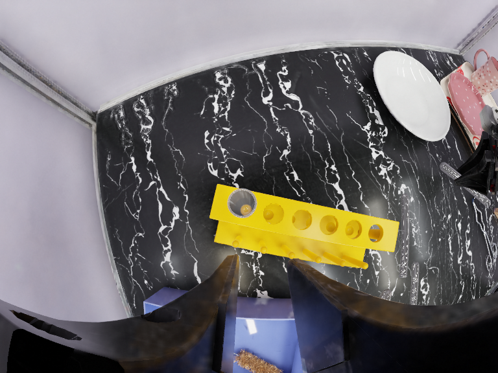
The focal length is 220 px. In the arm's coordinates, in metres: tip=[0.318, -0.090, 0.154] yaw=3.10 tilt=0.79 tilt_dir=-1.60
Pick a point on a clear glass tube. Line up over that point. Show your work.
Clear glass tube: pixel (242, 210)
Spot straight below the gripper: (257, 231)
Error right in the image ≈ -0.021 m
Error up in the image ≈ 0.029 m
Image right, in the arm's axes = (cos(yaw), sin(yaw)) = (cos(3.10), sin(3.10)) = (-0.999, 0.042)
Image up, in the arm's axes = (-sin(yaw), cos(yaw)) = (-0.042, -0.999)
Move = error right × image right + error up × image up = -0.021 × (-0.999, 0.042) + 0.029 × (-0.042, -0.999) = (0.020, -0.030) m
New position = tip + move = (0.318, -0.090) + (0.020, -0.030) = (0.338, -0.120) m
Length of the move = √(0.020² + (-0.030)²) = 0.036 m
Lined up to begin with (within 0.02 m)? 0.036 ≥ 0.02, so no
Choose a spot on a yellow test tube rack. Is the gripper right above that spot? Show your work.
Yellow test tube rack: pixel (340, 243)
Spot straight below the gripper: (257, 231)
Error right in the image ≈ 0.093 m
Error up in the image ≈ -0.011 m
Image right, in the arm's axes = (cos(yaw), sin(yaw)) = (cos(3.10), sin(3.10)) = (-0.999, 0.042)
Image up, in the arm's axes = (-sin(yaw), cos(yaw)) = (-0.042, -0.999)
Move = error right × image right + error up × image up = 0.093 × (-0.999, 0.042) + (-0.011) × (-0.042, -0.999) = (-0.092, 0.015) m
New position = tip + move = (0.318, -0.090) + (-0.092, 0.015) = (0.226, -0.075) m
Length of the move = √((-0.092)² + 0.015²) = 0.093 m
Lined up (within 0.02 m)? 0.093 ≥ 0.02, so no
